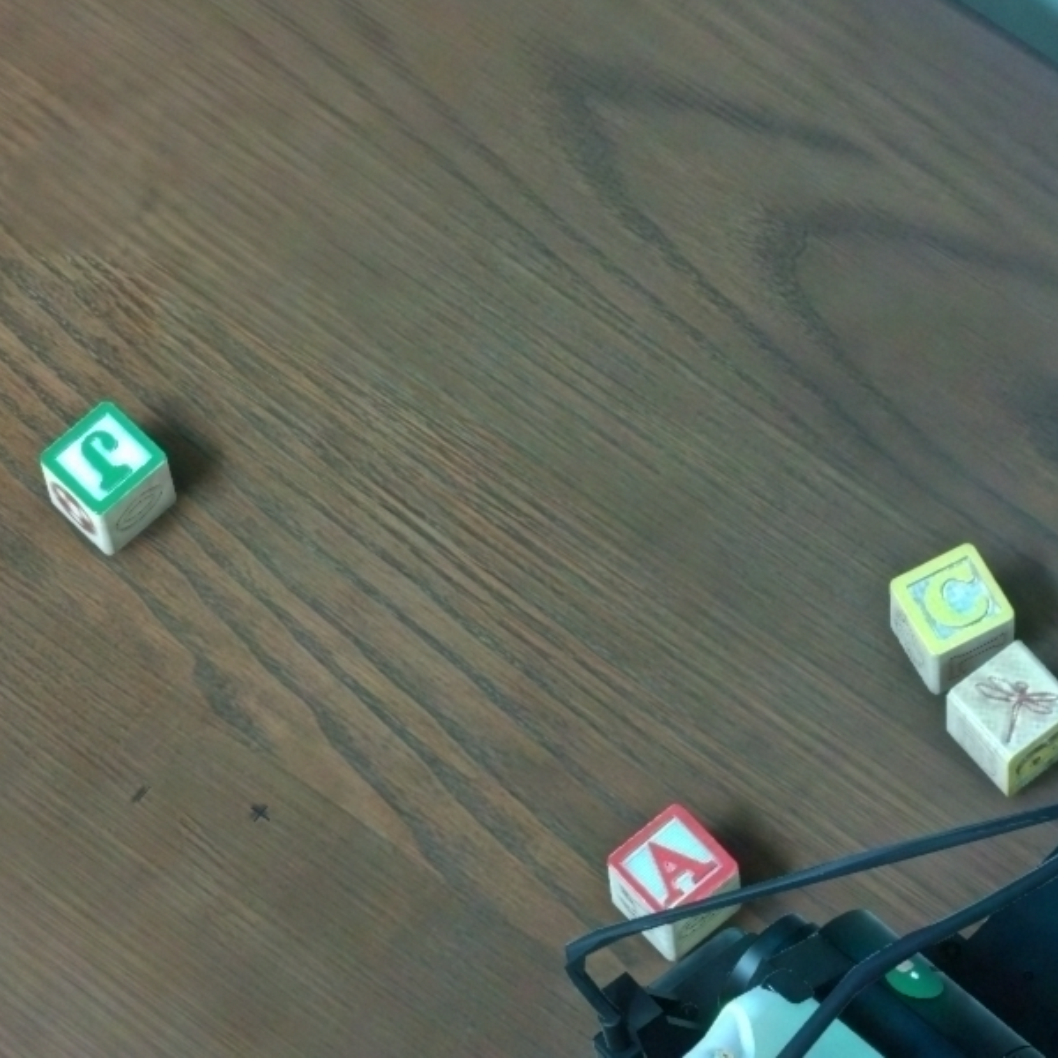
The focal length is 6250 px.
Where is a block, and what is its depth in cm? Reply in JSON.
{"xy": [90, 468], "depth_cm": 199.0}
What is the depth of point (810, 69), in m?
2.078
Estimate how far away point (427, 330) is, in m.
2.039
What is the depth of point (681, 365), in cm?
202.9
